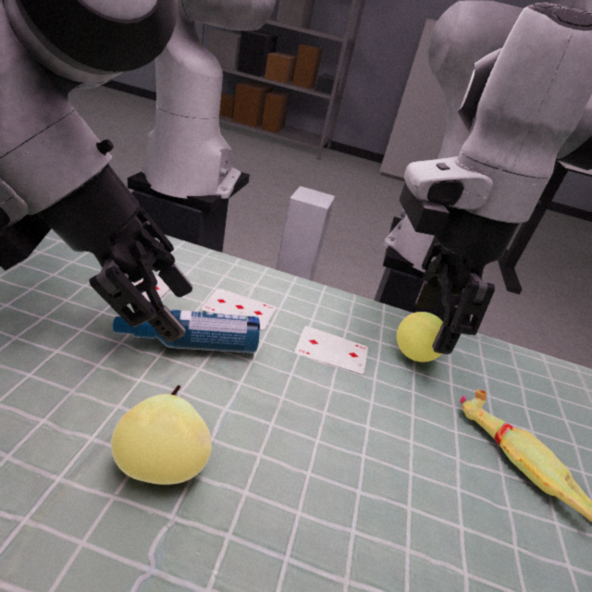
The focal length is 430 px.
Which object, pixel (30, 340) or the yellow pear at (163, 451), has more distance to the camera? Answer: I think pixel (30, 340).
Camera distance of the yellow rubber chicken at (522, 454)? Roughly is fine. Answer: Roughly 43 cm from the viewpoint.
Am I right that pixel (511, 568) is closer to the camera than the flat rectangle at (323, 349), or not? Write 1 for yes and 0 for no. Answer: 1
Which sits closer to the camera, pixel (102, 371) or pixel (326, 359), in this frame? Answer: It's pixel (102, 371).
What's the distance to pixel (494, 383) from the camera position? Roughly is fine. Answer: About 55 cm from the camera.
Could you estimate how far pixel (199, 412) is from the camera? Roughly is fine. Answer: It's 42 cm away.
